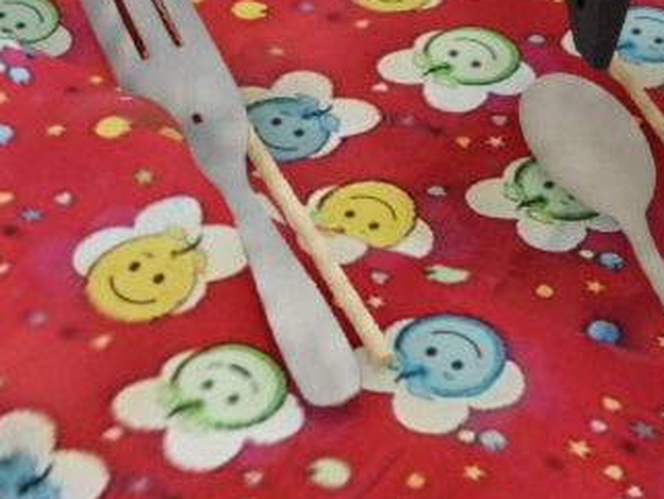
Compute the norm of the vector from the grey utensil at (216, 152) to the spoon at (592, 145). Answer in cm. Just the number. 10
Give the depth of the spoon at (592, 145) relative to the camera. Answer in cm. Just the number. 58
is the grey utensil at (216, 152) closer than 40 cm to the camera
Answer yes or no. No.
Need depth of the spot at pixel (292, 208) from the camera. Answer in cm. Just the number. 55
